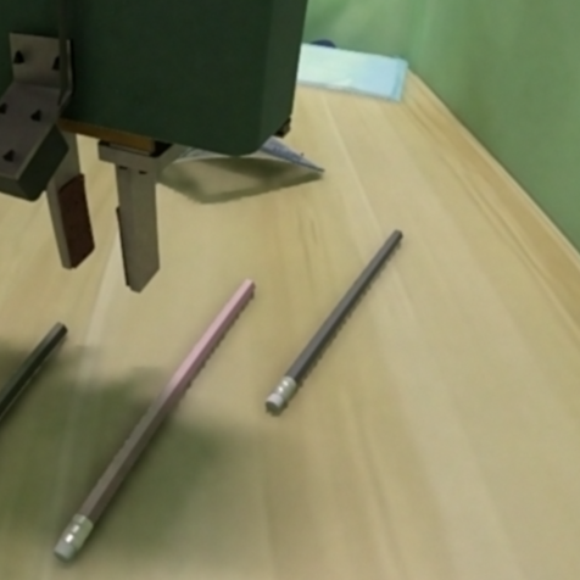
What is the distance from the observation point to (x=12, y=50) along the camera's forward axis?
0.598 feet

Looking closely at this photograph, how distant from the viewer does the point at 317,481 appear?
241mm

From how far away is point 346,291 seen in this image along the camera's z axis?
1.167ft

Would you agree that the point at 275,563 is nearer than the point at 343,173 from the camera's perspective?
Yes

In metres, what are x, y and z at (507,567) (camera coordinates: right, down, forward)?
(0.079, 0.108, 0.208)

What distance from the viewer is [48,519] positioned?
212mm

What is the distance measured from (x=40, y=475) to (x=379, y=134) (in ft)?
1.535

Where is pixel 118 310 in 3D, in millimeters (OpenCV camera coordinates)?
(-92, 11, 321)

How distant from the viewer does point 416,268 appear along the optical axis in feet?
1.264

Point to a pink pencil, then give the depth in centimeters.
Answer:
[154, 413], 25.4 centimeters

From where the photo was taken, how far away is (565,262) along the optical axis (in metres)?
0.415

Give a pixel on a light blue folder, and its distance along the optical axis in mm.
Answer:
[345,76], 751 mm

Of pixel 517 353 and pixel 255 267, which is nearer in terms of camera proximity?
pixel 517 353

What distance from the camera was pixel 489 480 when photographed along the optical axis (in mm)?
245

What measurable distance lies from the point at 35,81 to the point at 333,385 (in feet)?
0.611

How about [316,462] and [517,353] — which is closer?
[316,462]

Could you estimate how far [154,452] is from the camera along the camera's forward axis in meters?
0.246

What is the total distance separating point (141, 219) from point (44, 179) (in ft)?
0.183

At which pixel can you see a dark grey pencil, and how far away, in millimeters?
(345, 304), 333 millimeters

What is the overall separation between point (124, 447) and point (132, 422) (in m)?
0.022
